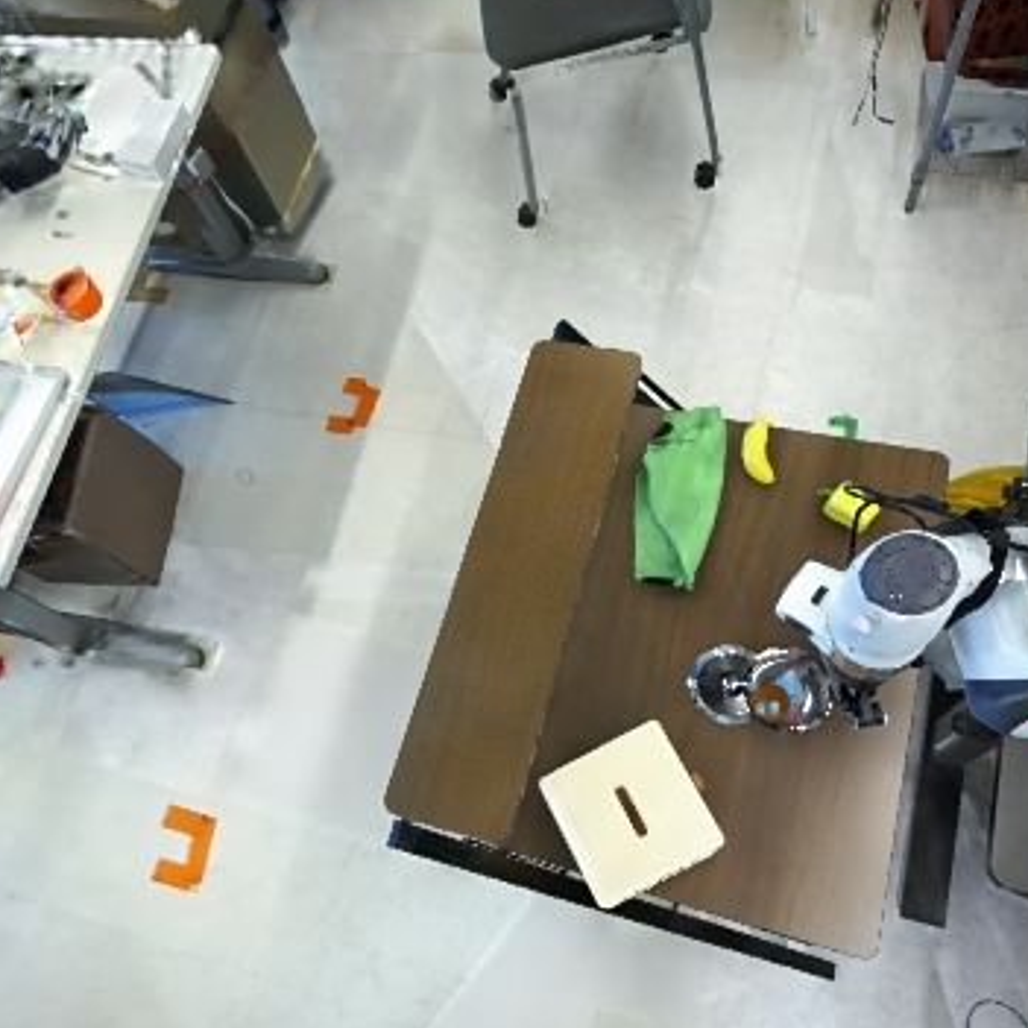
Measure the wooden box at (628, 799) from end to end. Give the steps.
Physical size: about 15.0 cm
Endpoints: (602, 747), (668, 878)
Size in pixels = sqrt((668 - 602)^2 + (878 - 747)^2) = 147 px
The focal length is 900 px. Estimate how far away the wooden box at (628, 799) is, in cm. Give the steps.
Depth = focal length * physical size / size in pixels = 900 * 15.0 / 147 = 91.8 cm
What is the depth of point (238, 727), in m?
1.960
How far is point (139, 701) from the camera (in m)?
2.028
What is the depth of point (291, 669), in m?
1.990
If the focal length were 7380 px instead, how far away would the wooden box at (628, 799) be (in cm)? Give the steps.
Depth = focal length * physical size / size in pixels = 7380 * 15.0 / 147 = 753.1 cm
